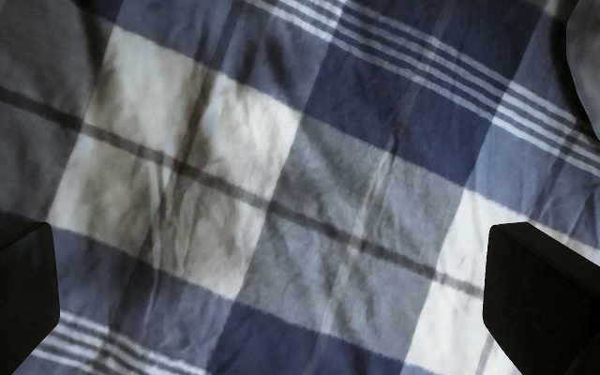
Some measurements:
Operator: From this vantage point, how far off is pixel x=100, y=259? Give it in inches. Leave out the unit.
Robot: 16.4
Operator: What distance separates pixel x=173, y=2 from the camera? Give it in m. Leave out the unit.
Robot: 0.397
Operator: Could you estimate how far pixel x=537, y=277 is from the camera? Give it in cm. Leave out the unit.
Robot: 8.4
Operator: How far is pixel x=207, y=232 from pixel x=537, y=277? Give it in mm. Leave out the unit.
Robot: 349
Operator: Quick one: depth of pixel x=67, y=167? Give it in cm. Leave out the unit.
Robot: 40.3
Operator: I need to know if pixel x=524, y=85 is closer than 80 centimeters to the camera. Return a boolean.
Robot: True
